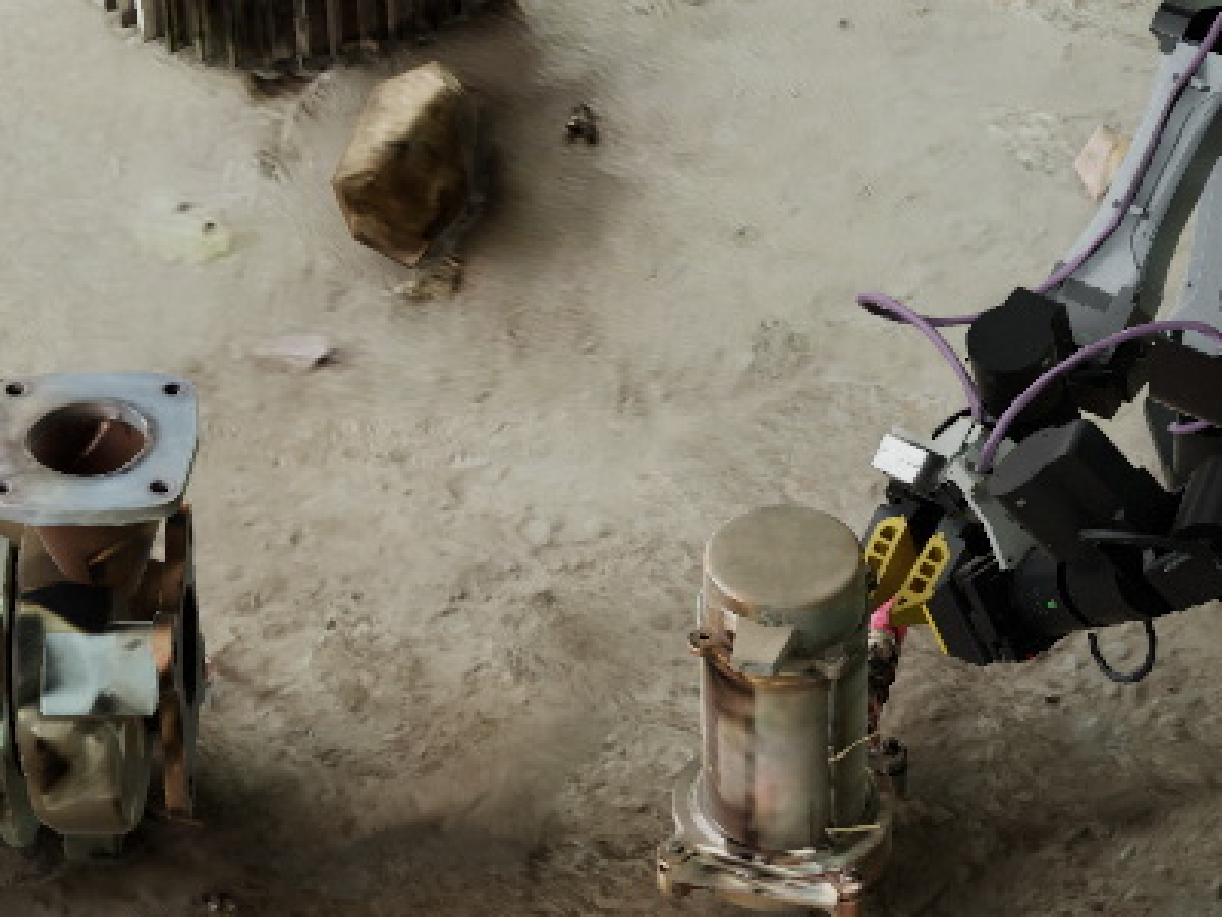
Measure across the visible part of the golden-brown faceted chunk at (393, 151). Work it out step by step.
Physical size ≈ 10.8 cm
Endpoints: (351, 132), (470, 186)
Size in the image = sqrt((470 - 351)^2 + (186 - 132)^2) = 131 px
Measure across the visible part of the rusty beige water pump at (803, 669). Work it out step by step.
Physical size ≈ 27.0 cm
Endpoints: (768, 910), (826, 513)
Size in the image = sqrt((826 - 768)^2 + (910 - 513)^2) = 401 px
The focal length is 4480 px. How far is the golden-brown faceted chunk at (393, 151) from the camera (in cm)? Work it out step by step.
Depth = focal length * physical size / size in the image = 4480 * 10.8 / 131 = 369.3 cm
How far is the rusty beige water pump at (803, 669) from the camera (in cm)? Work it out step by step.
Depth = focal length * physical size / size in the image = 4480 * 27.0 / 401 = 301.6 cm
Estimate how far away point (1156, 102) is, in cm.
305.7
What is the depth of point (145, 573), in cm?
304.4
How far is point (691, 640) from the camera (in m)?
2.895
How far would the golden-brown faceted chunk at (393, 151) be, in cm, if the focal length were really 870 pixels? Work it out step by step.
Depth = focal length * physical size / size in the image = 870 * 10.8 / 131 = 71.7 cm
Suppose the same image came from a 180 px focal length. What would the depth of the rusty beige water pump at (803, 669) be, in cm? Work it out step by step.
Depth = focal length * physical size / size in the image = 180 * 27.0 / 401 = 12.1 cm
